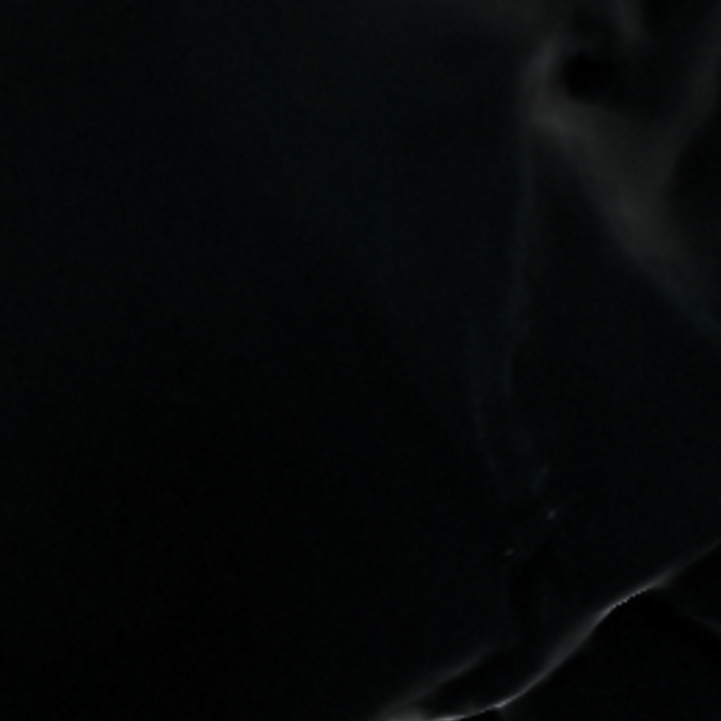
1. Please determine whether point column 501, row 647 is closer to the camera than point column 34, row 164. Answer yes or no.
yes
2. Please determine whether point column 89, row 587 is closer to the camera than point column 429, row 250. Answer yes or no.
no
3. Please determine whether point column 136, row 487 is closer to the camera than point column 520, row 169. Answer yes or no.
no
4. the depth at point column 426, row 125? Round it. Don't use digits.
five inches
5. What's the spatial distance between point column 89, row 587 and point column 426, row 125? Round it. Don't use digits.
four inches
